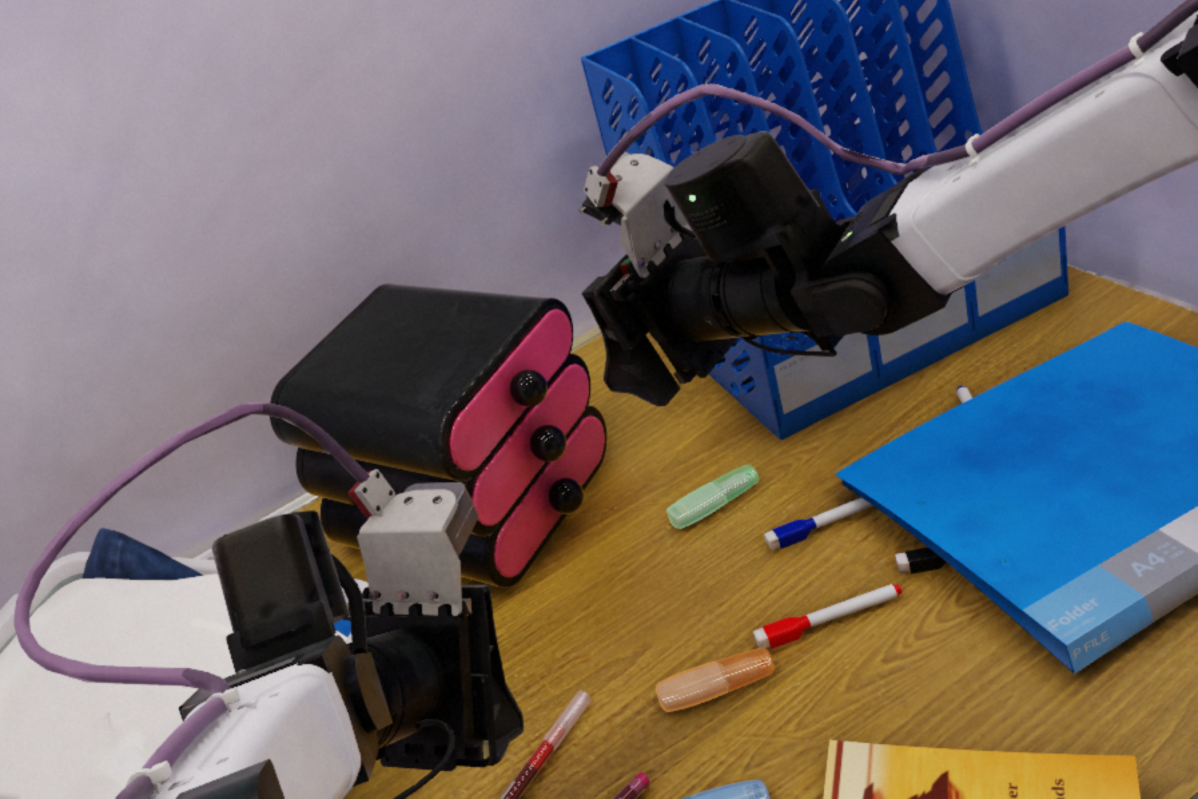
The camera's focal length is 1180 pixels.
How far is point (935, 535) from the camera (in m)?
0.858
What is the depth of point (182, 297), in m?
1.071
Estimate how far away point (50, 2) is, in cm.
93.8
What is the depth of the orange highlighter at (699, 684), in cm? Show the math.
Physical size ≈ 4.8 cm
Endpoints: (658, 699), (722, 676)
Apparent size = √((722 − 658)² + (699 − 676)²) = 68 px
Depth = focal length × physical size / apparent size = 1180 × 4.8 / 68 = 83.3 cm
